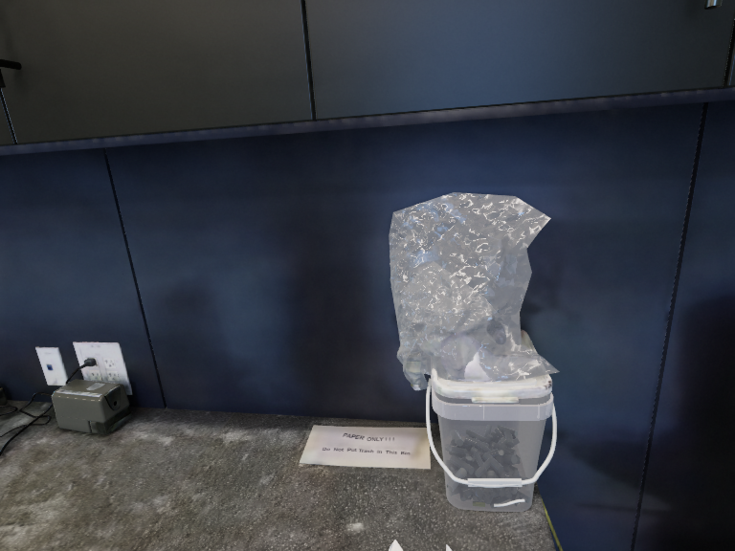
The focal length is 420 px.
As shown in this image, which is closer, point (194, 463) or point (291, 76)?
point (291, 76)

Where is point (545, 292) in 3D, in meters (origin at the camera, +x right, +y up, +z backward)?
(0.355, -0.033, -0.831)

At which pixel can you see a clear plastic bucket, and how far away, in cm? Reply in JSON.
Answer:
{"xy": [506, 477], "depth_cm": 69.9}

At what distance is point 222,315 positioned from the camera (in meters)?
0.977

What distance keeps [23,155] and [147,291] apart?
1.315 feet

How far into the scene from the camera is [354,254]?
0.876 m

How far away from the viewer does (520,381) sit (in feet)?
2.189

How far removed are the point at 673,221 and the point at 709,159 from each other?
0.373 ft

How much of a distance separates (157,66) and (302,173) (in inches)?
14.14

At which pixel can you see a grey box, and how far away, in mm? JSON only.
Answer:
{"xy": [87, 415], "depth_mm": 999}

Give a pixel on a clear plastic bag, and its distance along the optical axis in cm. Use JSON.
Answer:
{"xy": [476, 312], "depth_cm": 68.5}

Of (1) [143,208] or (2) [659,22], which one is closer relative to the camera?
(2) [659,22]

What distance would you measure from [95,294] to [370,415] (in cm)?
73.2

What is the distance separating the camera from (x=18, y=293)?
106.1 cm

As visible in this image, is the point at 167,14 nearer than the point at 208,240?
Yes

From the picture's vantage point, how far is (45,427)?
1050 mm

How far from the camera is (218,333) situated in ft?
3.262

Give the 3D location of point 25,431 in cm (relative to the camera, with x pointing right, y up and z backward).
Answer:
(-84.8, -38.8, -103.7)

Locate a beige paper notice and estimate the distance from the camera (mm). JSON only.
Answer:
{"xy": [345, 442], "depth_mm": 921}

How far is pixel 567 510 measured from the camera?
977 mm

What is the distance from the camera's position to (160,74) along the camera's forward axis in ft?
1.681
